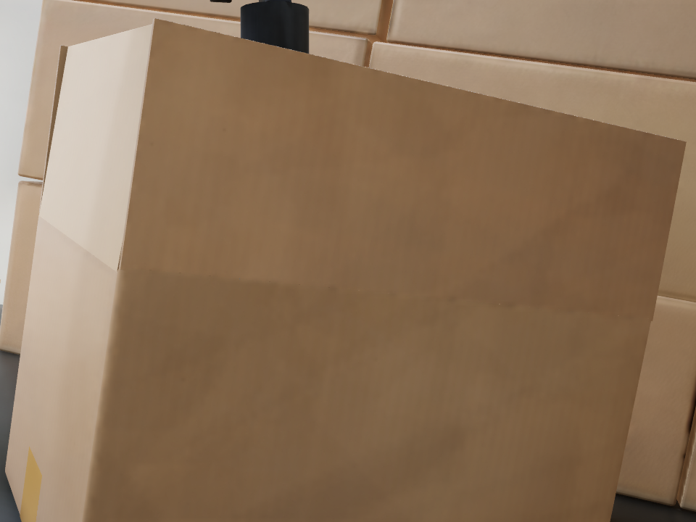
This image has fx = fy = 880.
The surface at (235, 26) and the surface at (56, 437) are 52.7 centimetres apart.
The depth at the surface at (435, 184) is 49.9 centimetres.
The surface at (440, 331) and the surface at (435, 184) sit about 8.6 centimetres from each other.
The camera sees the surface at (549, 360) at a depth of 55.9 centimetres.
Straight-line distance, the surface at (110, 245) to the surface at (549, 360): 28.2 centimetres.
Between the surface at (440, 331) and the surface at (235, 26), the one more in the foreground is the surface at (440, 331).
The surface at (72, 139) is at a depth of 55.8 centimetres.
